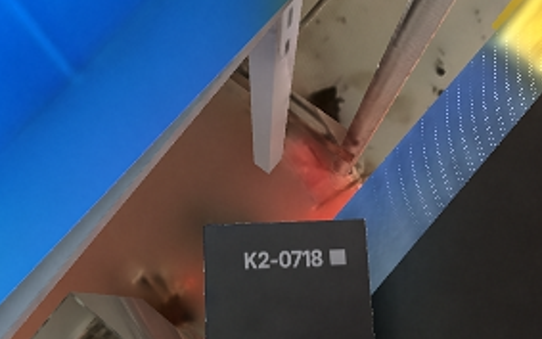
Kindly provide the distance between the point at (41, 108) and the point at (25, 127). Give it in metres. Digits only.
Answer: 0.012
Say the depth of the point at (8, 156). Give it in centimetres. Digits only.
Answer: 21.7
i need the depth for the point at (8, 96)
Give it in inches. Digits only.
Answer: 7.7
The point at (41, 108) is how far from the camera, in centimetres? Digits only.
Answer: 21.8
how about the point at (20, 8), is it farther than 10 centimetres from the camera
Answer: yes
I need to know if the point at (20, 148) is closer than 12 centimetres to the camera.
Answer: no
